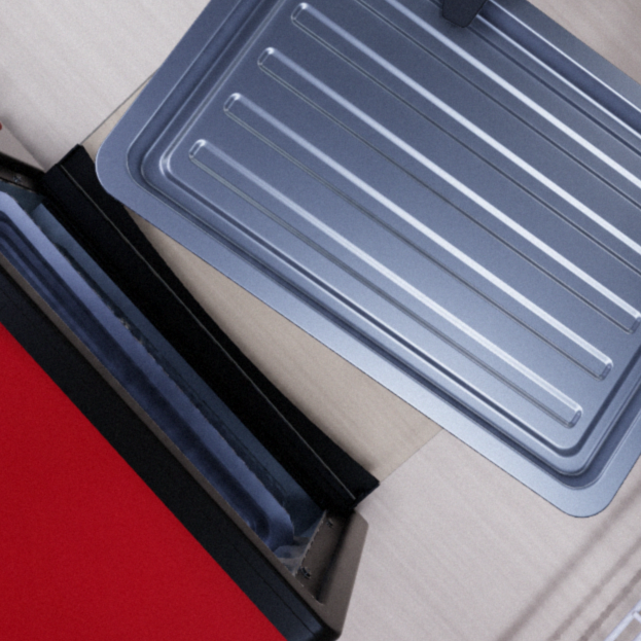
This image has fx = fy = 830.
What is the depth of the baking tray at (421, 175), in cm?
31.6
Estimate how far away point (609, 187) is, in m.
0.321
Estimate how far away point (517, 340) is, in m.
0.312
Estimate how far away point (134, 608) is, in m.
0.280
